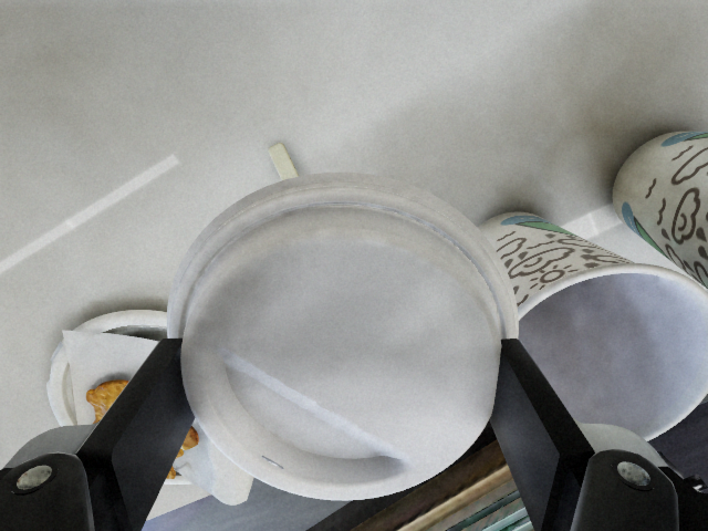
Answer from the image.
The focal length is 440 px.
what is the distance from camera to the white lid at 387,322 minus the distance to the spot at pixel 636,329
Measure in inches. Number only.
-4.3

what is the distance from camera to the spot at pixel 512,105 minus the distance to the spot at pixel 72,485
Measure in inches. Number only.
6.8

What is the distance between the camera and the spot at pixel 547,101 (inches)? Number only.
9.2

